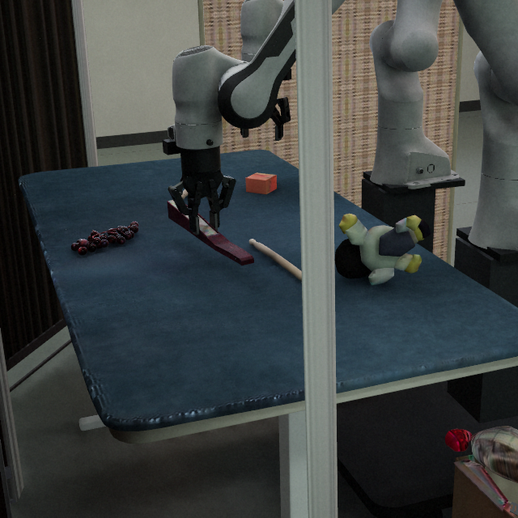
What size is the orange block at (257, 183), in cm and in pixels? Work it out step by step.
Physical size ~ 7.8 cm
Edge pixels: (246, 183), (276, 183)
Size in the image = 276 - 246 = 30 px
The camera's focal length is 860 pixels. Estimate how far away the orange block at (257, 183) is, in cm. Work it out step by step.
Depth = focal length * physical size / size in the image = 860 * 7.8 / 30 = 223.6 cm
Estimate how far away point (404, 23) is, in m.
1.969
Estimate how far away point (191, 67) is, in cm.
151.8
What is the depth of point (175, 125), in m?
1.586
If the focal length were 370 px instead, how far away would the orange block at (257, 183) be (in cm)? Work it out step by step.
Depth = focal length * physical size / size in the image = 370 * 7.8 / 30 = 96.2 cm
